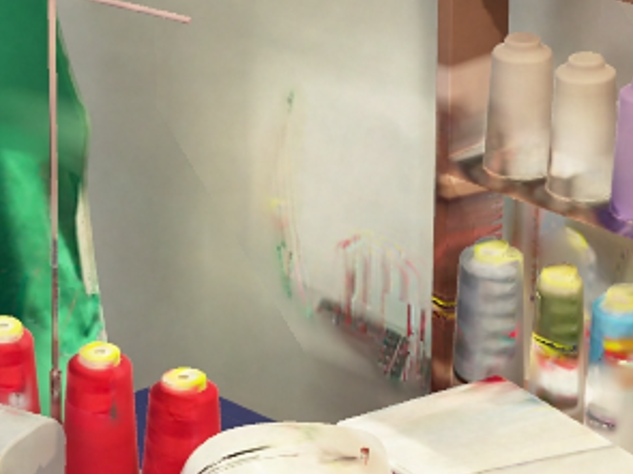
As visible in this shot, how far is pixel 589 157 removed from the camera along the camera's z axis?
2930mm

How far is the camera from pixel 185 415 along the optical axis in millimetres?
2735

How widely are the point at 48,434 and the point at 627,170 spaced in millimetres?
525

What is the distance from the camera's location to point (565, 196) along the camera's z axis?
9.663 ft

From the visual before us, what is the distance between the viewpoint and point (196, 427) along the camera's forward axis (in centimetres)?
274.2

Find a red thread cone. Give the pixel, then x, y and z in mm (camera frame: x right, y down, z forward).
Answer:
[95,400], at (-168, 124, 2767)

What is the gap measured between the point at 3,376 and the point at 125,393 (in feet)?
0.328

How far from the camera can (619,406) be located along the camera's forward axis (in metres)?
2.971

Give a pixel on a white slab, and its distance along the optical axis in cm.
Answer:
(475, 445), 278.0 cm

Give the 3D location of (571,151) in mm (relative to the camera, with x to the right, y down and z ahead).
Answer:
(206, -69, 2930)

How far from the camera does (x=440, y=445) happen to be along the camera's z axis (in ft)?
9.119

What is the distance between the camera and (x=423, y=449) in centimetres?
277.3

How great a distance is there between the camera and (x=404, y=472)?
274.7 cm

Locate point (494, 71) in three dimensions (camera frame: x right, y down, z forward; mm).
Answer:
(145, -135, 2966)
